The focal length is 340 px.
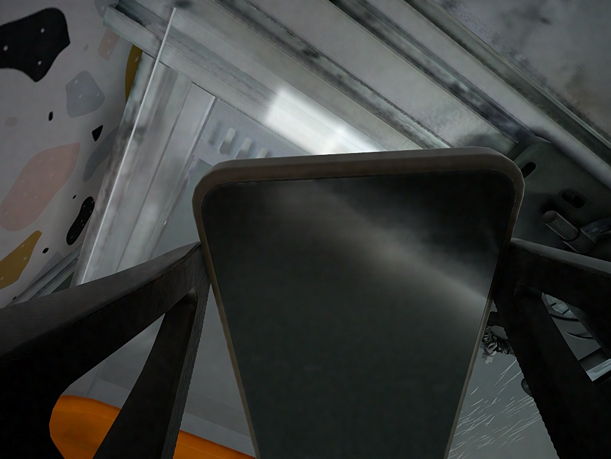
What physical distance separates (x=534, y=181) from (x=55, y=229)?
0.32 metres

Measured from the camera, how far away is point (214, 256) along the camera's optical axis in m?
0.09

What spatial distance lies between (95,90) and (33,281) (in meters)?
0.16

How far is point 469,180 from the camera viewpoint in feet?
0.24

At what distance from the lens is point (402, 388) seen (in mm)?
111

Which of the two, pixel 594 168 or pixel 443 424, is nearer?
pixel 443 424

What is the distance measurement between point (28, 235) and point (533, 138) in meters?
0.31

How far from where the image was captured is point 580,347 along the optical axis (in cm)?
26.5

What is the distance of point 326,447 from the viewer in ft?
0.42

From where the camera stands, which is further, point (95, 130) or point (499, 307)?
point (95, 130)

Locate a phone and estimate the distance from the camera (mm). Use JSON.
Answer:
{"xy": [376, 339], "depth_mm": 100}

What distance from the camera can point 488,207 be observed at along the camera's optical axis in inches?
3.05

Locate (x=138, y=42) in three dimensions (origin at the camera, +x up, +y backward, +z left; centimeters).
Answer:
(9.9, -18.0, 8.8)

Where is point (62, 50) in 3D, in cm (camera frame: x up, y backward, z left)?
(8.4, -16.0, 11.5)

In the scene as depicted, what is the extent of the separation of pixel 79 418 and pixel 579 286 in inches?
17.96

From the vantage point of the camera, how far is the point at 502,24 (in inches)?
6.48

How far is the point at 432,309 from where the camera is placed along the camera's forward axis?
0.09 meters

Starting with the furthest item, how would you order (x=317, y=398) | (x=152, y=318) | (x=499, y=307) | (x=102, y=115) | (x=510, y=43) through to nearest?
(x=102, y=115) > (x=510, y=43) > (x=317, y=398) > (x=499, y=307) > (x=152, y=318)
